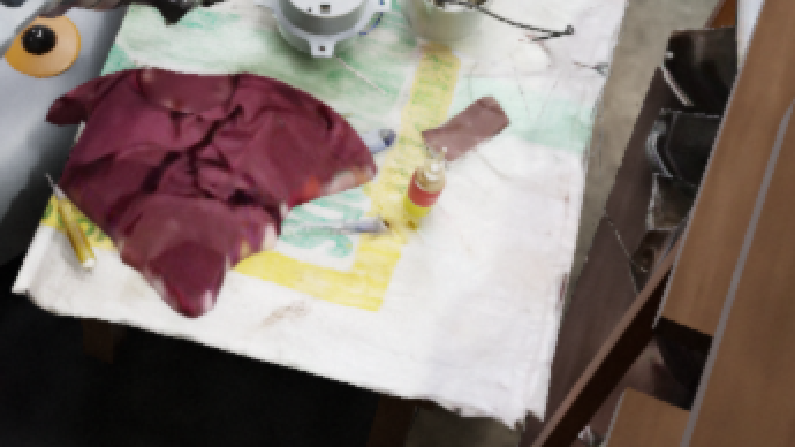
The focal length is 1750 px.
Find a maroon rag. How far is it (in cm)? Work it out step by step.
Pixel: (240, 157)
Edge pixels: (102, 230), (283, 82)
Apparent span = √((283 - 102)² + (230 - 82)²) = 234 px
Real span ≈ 26.3 cm
Depth = focal length × real span / apparent span = 1750 × 26.3 / 234 = 196.7 cm
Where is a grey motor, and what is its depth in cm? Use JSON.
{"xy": [339, 17], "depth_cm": 193.9}
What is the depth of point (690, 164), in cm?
206.0
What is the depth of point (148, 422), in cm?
213.0
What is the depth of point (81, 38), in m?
2.110
